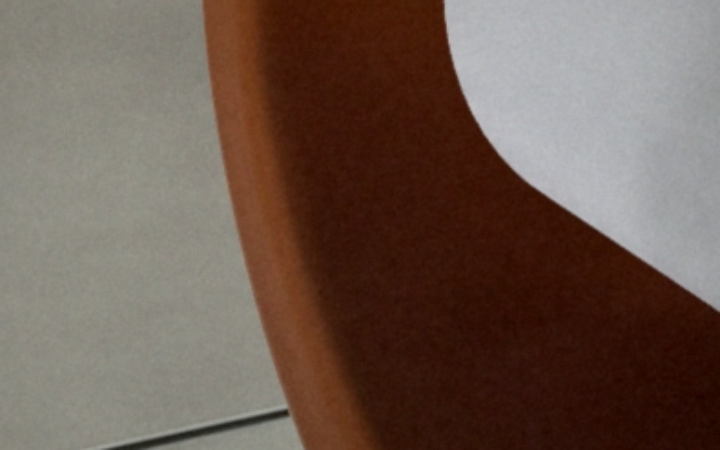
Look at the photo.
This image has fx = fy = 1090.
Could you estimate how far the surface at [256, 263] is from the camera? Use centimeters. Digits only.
34.5
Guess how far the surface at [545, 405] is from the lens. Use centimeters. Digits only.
29.8
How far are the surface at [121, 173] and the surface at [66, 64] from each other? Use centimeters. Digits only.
5.8
